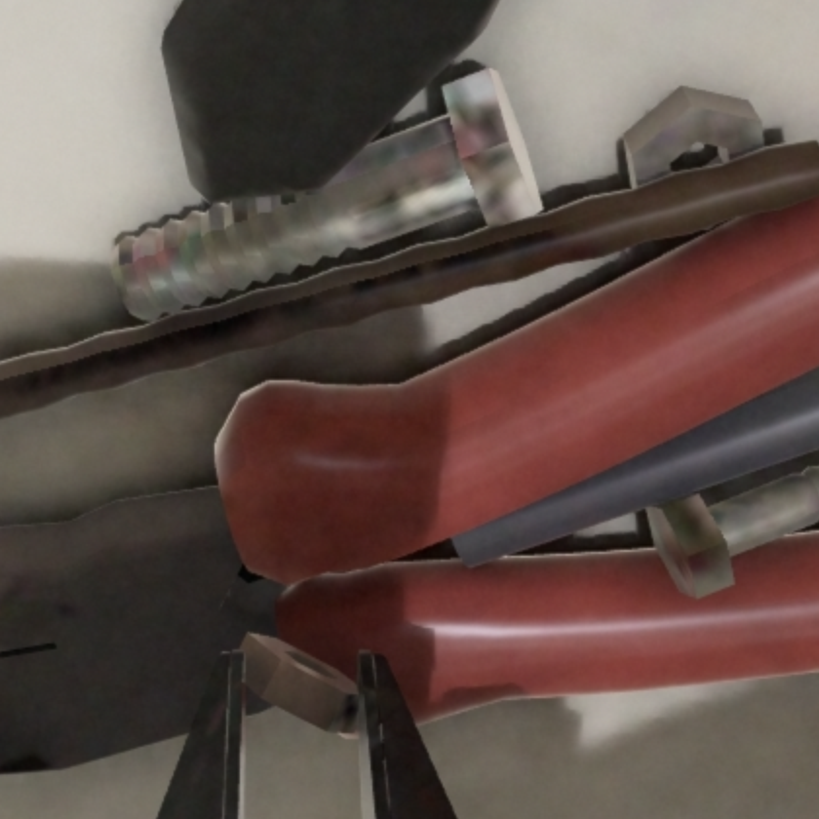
Input: Compute the distance along the gripper's forward axis from the finger tips to the silver bolt at x=348, y=207. Give it in m. No need to be exact.
Output: 0.01
Input: distance left right from fingers to the bolt at x=704, y=543? Give it in m. No need to be exact.
Output: 0.04 to the right
